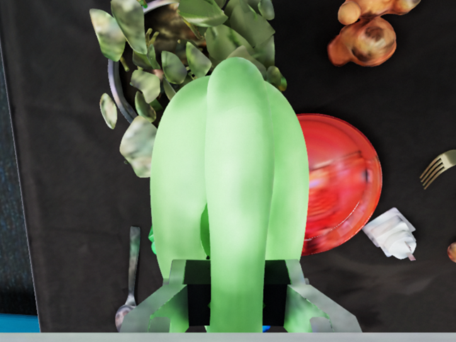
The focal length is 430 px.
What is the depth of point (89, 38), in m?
0.491
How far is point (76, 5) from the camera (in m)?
0.477
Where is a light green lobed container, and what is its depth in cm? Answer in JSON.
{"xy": [227, 135], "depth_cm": 11.7}
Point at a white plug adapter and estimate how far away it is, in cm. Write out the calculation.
Pixel: (381, 232)
Endpoints: (377, 216), (415, 260)
Span in pixels = √((415 - 377)² + (260 - 216)²) = 58 px
Physical span ≈ 7.4 cm
Distance = focal length · physical span / span in pixels = 430 · 7.4 / 58 = 54.9 cm
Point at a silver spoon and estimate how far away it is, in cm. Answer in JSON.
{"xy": [134, 239], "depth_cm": 60.1}
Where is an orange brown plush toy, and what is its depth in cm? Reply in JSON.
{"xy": [372, 30], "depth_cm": 43.8}
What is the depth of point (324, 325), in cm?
12.0
